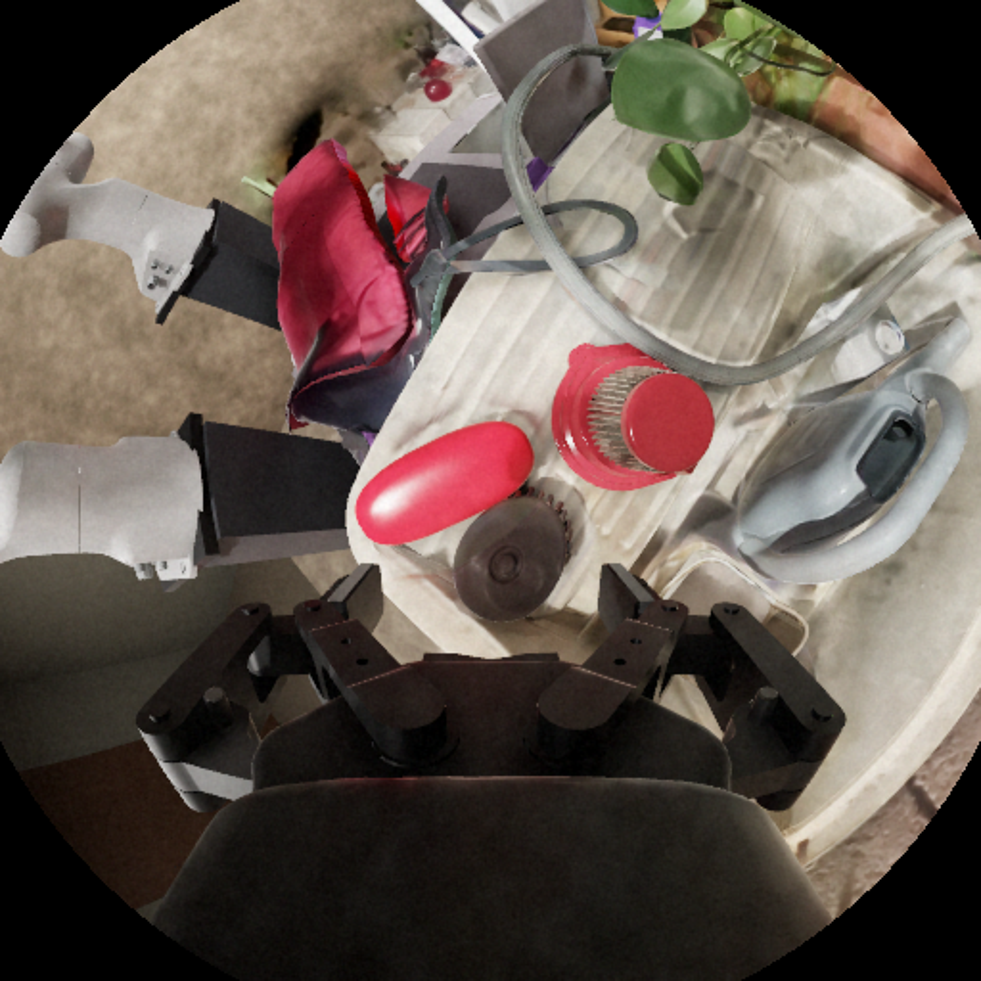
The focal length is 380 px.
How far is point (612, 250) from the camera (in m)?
0.210
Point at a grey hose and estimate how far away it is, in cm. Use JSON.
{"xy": [615, 315], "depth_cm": 21.2}
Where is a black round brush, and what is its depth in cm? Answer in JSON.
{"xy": [493, 558], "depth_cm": 24.0}
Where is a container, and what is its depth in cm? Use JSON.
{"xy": [788, 627], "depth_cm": 30.5}
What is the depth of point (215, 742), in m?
0.048
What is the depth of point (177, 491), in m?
0.298
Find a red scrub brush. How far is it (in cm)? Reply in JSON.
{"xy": [487, 460], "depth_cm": 23.1}
